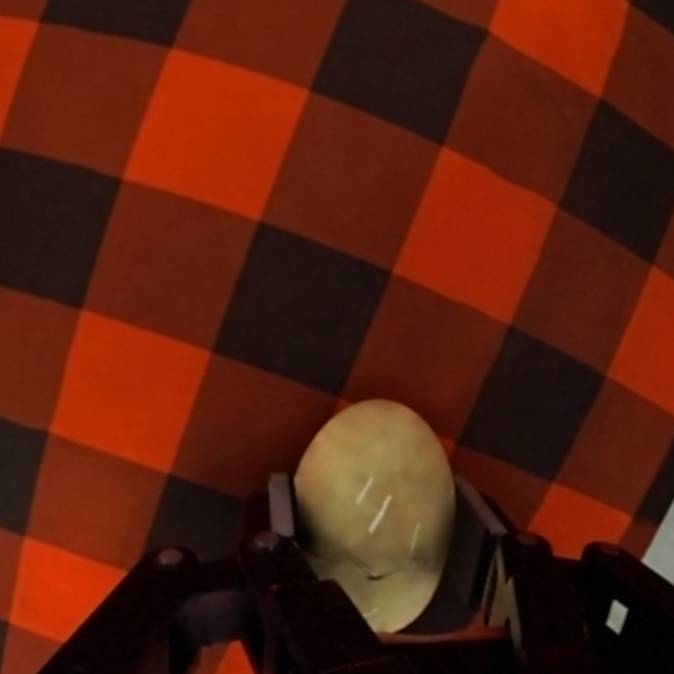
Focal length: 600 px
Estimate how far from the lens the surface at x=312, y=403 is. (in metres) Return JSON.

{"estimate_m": 0.179}

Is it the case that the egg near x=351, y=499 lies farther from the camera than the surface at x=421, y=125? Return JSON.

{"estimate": false}

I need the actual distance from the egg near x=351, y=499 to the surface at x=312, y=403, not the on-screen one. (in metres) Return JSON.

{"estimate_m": 0.050}

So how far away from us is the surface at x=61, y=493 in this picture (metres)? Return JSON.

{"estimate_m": 0.174}

